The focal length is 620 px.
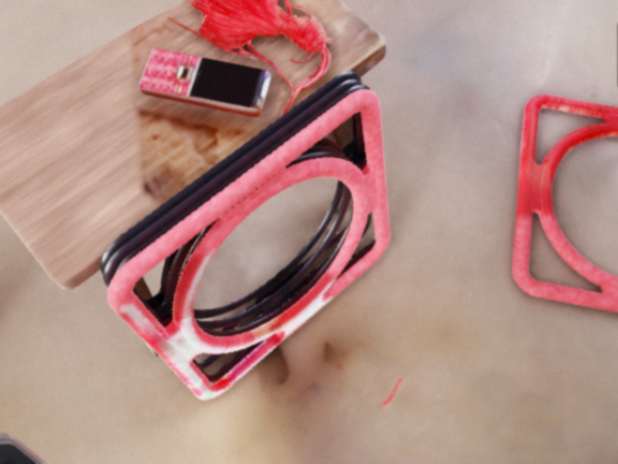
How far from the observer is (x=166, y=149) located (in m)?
0.600

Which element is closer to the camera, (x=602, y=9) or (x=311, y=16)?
(x=311, y=16)

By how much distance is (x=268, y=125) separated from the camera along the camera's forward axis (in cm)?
61.2

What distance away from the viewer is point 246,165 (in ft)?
1.935

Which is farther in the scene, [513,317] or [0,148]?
[513,317]

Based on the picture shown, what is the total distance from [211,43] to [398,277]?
41.9cm

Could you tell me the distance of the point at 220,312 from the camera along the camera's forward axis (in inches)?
30.83

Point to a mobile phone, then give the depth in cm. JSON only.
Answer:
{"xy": [184, 73], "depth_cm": 60.6}

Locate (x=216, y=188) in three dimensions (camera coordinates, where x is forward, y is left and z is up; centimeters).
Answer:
(58.1, 8.7, 4.0)

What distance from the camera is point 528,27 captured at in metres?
1.043

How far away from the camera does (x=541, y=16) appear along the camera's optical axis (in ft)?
3.452

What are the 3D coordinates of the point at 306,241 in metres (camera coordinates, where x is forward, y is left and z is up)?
(0.896, 0.004, -0.013)

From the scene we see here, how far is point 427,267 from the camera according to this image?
2.905ft

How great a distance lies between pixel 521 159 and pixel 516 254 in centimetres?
15.3

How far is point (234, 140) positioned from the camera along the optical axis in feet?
1.985

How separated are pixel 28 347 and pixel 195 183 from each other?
16.72 inches

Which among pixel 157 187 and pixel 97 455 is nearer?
pixel 157 187

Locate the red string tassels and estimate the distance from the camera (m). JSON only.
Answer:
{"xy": [250, 19], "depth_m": 0.636}

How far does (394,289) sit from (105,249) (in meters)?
0.439
